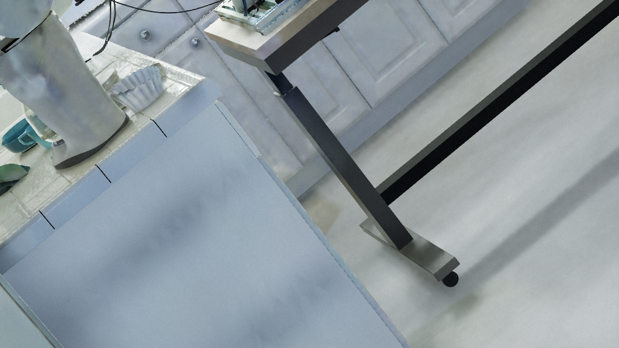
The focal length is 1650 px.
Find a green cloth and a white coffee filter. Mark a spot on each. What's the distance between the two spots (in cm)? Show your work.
Green cloth: at (11, 174), depth ≈ 394.1 cm
White coffee filter: at (135, 92), depth ≈ 370.8 cm
Gap in the image plane ≈ 37.1 cm
Depth gap = 394.1 − 370.8 = 23.3 cm
Straight-line distance = √(gap in the image plane² + depth gap²) = √(37.1² + 23.3²) = 43.8 cm
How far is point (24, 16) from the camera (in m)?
3.521
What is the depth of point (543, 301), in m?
3.874
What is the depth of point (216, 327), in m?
3.701
